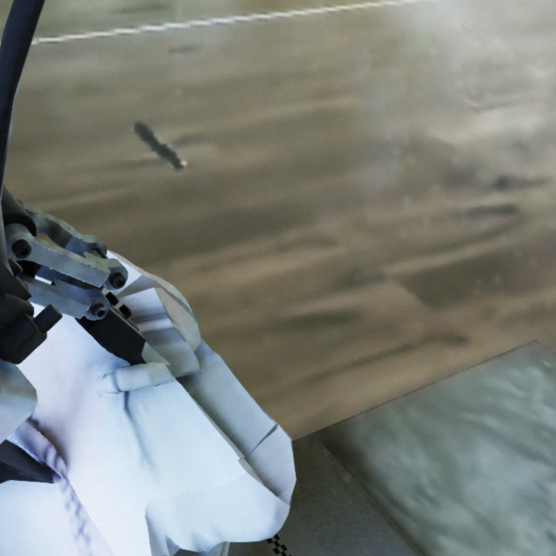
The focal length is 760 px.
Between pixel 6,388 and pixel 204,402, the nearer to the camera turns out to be pixel 6,388.
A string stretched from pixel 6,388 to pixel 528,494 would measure 46 centimeters.
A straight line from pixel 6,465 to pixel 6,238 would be 10 centimeters long.
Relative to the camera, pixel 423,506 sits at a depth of 52 centimeters.
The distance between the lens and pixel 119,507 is 30 centimeters.
